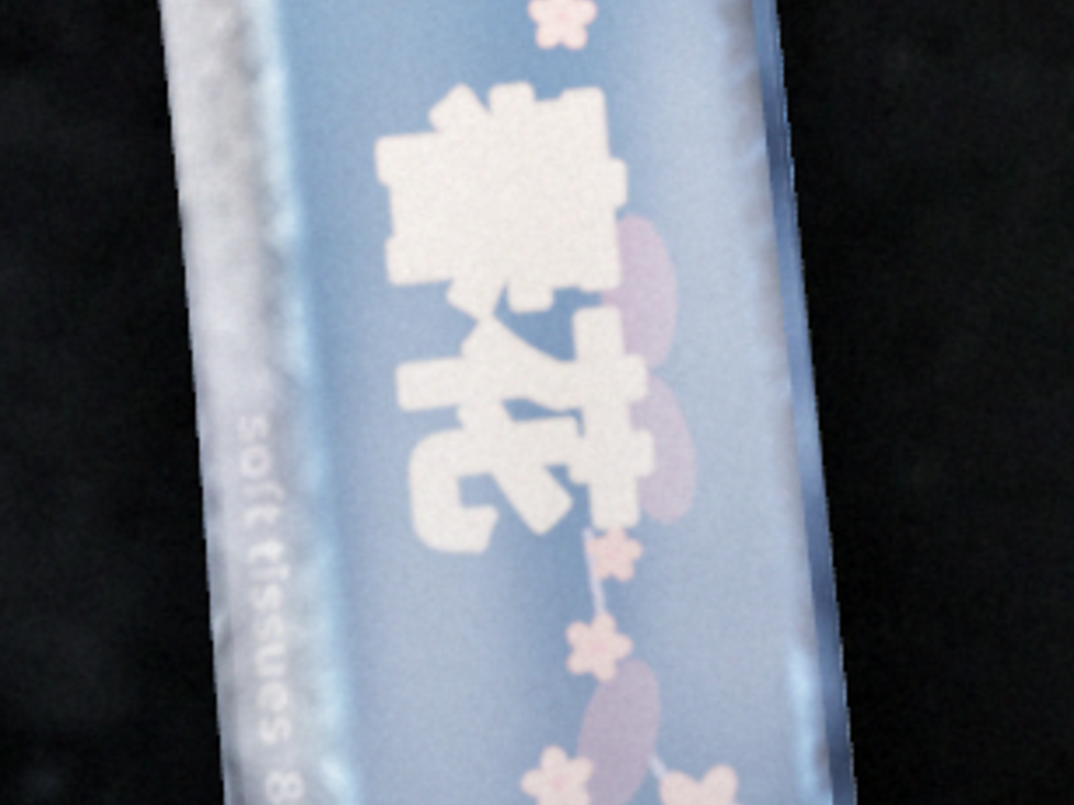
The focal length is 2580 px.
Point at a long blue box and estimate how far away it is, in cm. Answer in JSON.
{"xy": [470, 600], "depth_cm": 20.2}
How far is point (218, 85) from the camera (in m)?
0.201
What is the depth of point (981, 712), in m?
0.237
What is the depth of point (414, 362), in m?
0.202
